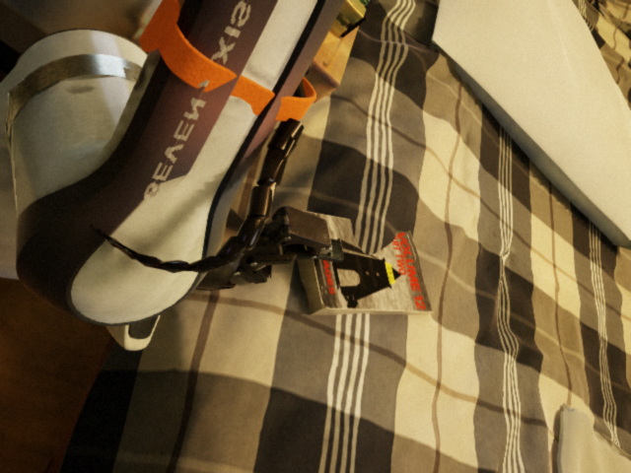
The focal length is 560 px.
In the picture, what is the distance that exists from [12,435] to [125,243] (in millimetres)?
840

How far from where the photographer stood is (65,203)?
25.0cm

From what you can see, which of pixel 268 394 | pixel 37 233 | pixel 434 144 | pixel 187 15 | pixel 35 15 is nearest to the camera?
pixel 187 15

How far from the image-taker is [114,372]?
558mm

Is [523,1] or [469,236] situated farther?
[523,1]

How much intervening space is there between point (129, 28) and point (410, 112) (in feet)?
1.866

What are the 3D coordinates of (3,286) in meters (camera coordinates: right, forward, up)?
(-0.537, 0.971, -0.086)

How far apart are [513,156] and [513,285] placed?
0.845 feet

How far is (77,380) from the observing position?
3.304 ft

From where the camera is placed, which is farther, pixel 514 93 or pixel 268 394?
pixel 514 93

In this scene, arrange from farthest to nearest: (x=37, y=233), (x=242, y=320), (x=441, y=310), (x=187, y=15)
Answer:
(x=441, y=310), (x=242, y=320), (x=37, y=233), (x=187, y=15)

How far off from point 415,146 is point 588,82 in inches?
20.14

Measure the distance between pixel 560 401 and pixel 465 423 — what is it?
0.825ft

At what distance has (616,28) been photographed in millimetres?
1556

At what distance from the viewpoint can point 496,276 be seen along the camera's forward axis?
2.709 ft

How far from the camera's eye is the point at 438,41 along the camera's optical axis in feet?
2.799

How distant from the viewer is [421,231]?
0.715 m

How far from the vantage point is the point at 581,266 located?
1059mm

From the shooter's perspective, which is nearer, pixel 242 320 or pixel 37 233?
pixel 37 233

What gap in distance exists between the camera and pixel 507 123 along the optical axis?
3.226 ft

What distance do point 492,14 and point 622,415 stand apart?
0.713 m

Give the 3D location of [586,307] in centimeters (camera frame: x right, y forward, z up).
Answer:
(48.8, 101.8, -12.9)

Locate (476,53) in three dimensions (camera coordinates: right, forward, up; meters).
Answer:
(0.252, 0.881, 0.285)
